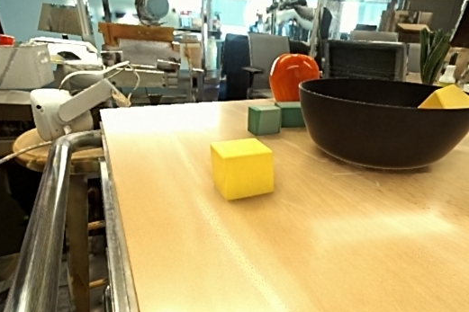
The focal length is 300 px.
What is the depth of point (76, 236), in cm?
61.2
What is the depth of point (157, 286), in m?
0.146
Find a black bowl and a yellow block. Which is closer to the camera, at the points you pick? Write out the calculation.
Black bowl: pixel (347, 111), depth ~ 24.6 cm
Yellow block: pixel (252, 167), depth ~ 22.2 cm
Depths: 22.2 < 24.6
Answer: yellow block
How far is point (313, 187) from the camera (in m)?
0.246
